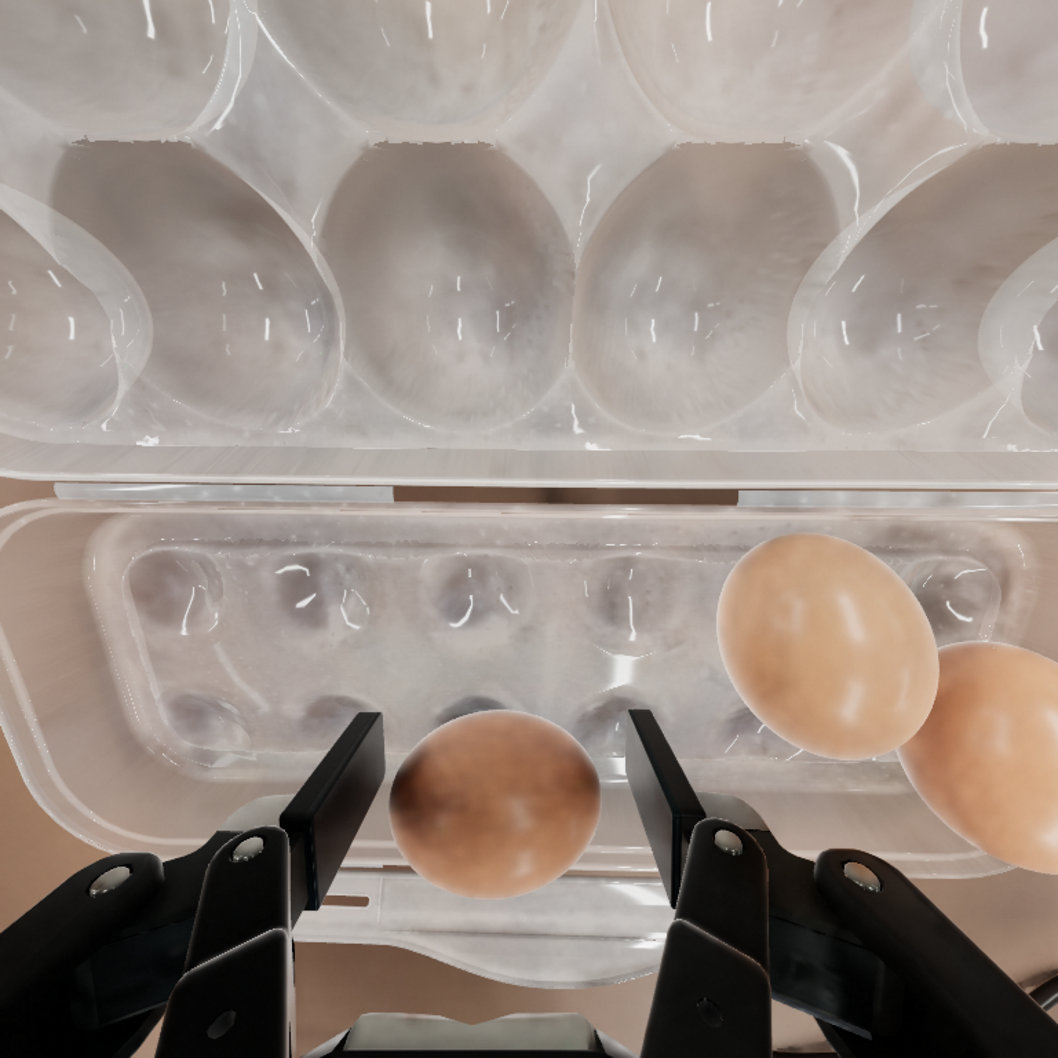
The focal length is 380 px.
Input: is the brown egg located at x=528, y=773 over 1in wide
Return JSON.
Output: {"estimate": true}
